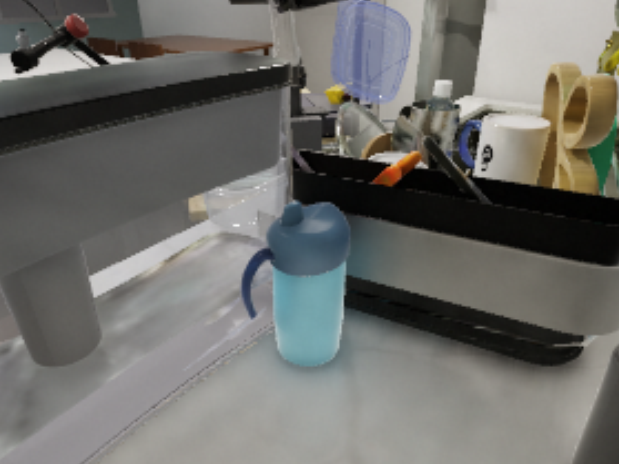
1. Compute the depth of the blue lunchbox lid located at column 382, row 32 in camera coordinates. Give it in centimetres.
In camera coordinates, the blue lunchbox lid located at column 382, row 32 has a depth of 66.8 cm.
2. How far from the camera would you say the spot at column 322, row 283 is? Give it in centimetres.
The camera's distance to the spot at column 322, row 283 comes out to 38.2 cm.
3. Is the gap between the camera and the drying rack located at column 533, row 296 smaller than 50 cm? True or false?
True.
